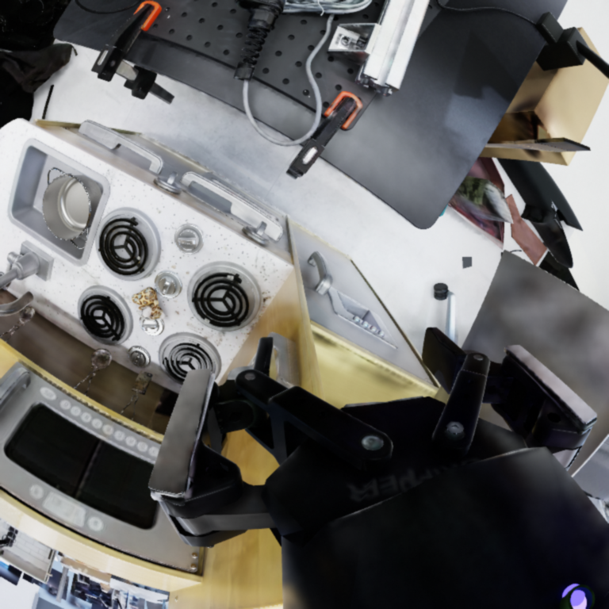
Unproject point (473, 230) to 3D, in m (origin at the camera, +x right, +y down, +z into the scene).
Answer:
(0.703, -0.308, 1.087)

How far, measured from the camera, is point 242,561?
0.593 feet

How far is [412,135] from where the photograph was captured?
0.300 metres

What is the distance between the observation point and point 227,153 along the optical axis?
903 millimetres

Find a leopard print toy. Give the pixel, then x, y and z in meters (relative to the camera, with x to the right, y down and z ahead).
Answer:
(152, 308), at (-0.269, 0.008, 0.486)

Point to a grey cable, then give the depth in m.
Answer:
(339, 7), 0.199 m

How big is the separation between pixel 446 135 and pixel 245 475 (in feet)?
1.465

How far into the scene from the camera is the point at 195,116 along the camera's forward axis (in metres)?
0.831

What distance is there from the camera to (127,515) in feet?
0.772

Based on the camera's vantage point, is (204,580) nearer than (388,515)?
No

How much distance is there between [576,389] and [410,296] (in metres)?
1.033

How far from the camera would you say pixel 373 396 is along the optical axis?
41.1 centimetres

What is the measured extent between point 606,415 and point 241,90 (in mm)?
476

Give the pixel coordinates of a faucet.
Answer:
(22,304)

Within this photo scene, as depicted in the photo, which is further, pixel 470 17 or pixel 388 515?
pixel 470 17

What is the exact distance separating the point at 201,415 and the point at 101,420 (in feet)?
1.095

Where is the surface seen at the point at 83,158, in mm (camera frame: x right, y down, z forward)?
(-386, -254, 382)

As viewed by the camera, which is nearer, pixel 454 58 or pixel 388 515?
pixel 388 515

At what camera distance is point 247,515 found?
63mm

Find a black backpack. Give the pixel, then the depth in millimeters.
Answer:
(67, 59), 600 millimeters

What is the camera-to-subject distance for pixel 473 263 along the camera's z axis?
115.4cm
